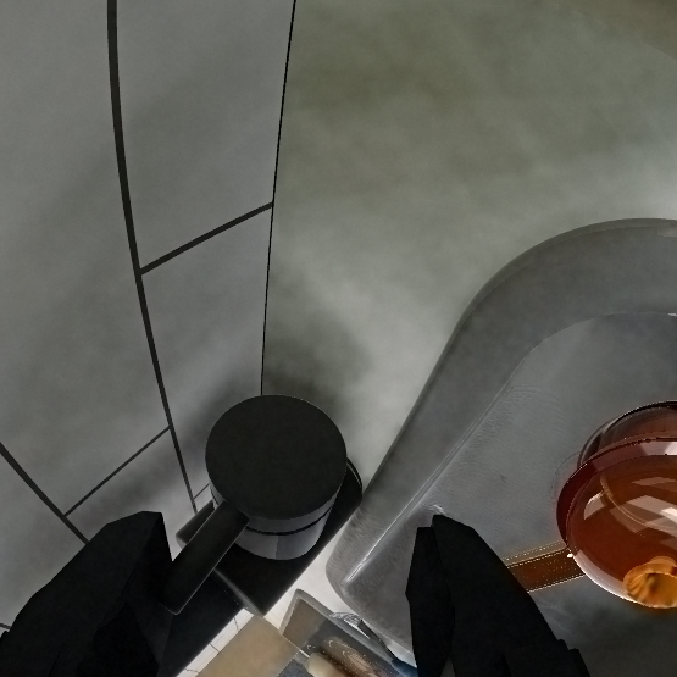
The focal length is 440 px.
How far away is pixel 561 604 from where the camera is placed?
205mm

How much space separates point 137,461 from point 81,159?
78mm

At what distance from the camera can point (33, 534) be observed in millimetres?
77

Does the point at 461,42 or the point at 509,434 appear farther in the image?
the point at 509,434

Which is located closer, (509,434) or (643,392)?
(643,392)

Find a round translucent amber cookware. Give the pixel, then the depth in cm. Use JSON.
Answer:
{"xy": [655, 493], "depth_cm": 9.6}

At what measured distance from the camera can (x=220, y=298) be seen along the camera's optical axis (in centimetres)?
9.8

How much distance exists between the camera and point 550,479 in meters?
0.169

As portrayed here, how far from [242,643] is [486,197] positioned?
56.5 centimetres

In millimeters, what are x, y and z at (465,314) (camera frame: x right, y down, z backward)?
(23, -5, -78)

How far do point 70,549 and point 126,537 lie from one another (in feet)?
0.129

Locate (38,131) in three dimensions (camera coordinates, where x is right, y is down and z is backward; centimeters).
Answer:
(-3.8, -2.8, -4.3)

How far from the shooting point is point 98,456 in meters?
0.087

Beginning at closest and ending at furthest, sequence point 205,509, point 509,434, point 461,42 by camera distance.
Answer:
point 461,42 < point 205,509 < point 509,434

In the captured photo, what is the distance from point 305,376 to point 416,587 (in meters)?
0.066

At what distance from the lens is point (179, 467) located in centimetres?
12.3

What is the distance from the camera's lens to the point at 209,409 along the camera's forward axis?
0.121 metres

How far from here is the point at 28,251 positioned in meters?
0.051
